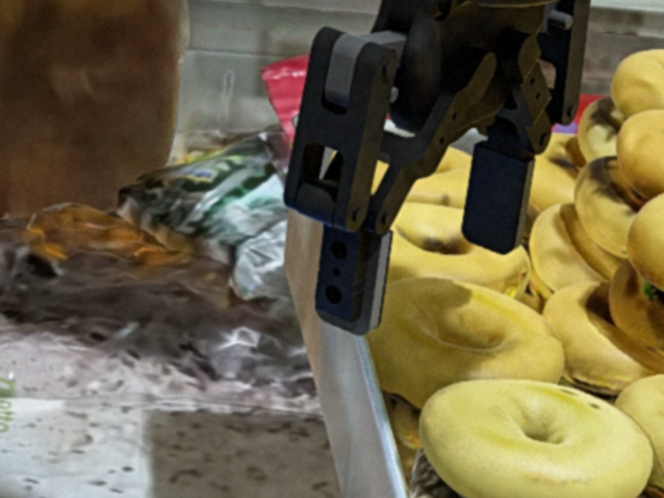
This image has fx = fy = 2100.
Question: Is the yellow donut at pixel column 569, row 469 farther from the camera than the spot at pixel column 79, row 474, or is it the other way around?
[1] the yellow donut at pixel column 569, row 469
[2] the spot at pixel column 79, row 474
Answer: [2] the spot at pixel column 79, row 474

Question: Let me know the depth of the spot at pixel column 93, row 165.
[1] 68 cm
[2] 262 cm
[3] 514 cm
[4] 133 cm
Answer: [4] 133 cm

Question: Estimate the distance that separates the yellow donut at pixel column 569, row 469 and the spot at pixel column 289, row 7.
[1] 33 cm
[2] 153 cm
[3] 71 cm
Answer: [3] 71 cm

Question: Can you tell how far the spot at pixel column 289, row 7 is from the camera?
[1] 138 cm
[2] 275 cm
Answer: [1] 138 cm

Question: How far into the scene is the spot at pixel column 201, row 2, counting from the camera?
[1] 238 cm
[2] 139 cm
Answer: [2] 139 cm

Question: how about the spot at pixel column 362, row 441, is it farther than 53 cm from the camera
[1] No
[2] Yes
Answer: [2] Yes

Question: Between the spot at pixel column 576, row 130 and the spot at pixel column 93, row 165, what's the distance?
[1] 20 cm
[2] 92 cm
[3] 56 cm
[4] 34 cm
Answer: [4] 34 cm

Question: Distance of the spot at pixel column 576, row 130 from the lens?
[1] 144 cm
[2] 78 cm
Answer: [1] 144 cm

